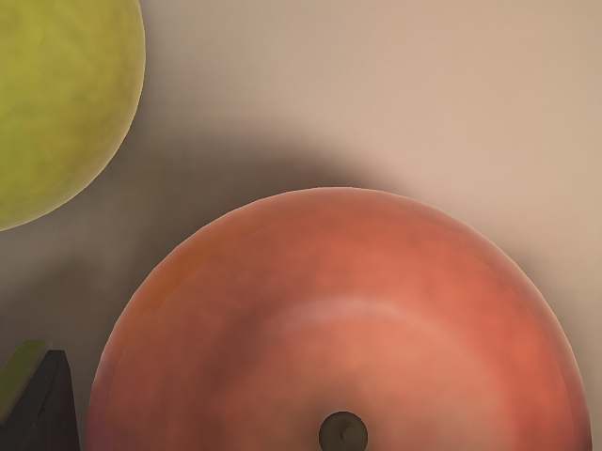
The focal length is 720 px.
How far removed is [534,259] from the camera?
0.146 m

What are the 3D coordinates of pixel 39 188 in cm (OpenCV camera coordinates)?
(-4.1, -0.6, 11.3)

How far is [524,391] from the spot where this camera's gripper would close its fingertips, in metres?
0.030

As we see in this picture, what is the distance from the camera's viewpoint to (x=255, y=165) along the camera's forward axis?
15.0 centimetres

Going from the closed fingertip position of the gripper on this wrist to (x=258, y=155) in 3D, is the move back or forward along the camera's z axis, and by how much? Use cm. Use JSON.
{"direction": "forward", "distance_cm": 4.6}

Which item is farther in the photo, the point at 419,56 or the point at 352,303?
the point at 419,56

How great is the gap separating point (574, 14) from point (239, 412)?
0.121m

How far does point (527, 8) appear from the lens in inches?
6.21

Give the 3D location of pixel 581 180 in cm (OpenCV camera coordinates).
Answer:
(5.8, -0.9, 15.0)

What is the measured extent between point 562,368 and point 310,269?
0.033 m

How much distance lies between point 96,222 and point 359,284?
0.081 metres

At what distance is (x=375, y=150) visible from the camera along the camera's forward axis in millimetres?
151

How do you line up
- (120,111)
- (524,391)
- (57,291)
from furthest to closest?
(57,291), (120,111), (524,391)

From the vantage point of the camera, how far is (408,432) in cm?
8.5

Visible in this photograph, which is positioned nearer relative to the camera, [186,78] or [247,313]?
[247,313]

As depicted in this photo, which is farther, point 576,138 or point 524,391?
point 576,138

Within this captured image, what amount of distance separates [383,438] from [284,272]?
0.077 feet

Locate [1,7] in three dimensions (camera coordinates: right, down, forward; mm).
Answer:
(-41, -30, 98)

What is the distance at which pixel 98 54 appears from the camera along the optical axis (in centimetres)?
10.9

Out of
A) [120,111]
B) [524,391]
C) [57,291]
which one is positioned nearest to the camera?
[524,391]

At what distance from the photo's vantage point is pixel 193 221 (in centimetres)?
14.8

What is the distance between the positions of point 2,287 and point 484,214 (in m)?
0.099

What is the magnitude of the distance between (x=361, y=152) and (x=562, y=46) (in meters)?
0.050

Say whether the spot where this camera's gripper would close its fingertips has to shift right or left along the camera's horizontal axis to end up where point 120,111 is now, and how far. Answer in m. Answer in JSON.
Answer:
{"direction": "left", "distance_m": 0.037}

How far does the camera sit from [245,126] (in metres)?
0.152

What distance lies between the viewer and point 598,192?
0.149 metres

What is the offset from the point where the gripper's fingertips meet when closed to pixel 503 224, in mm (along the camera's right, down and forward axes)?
(34, -28, 43)
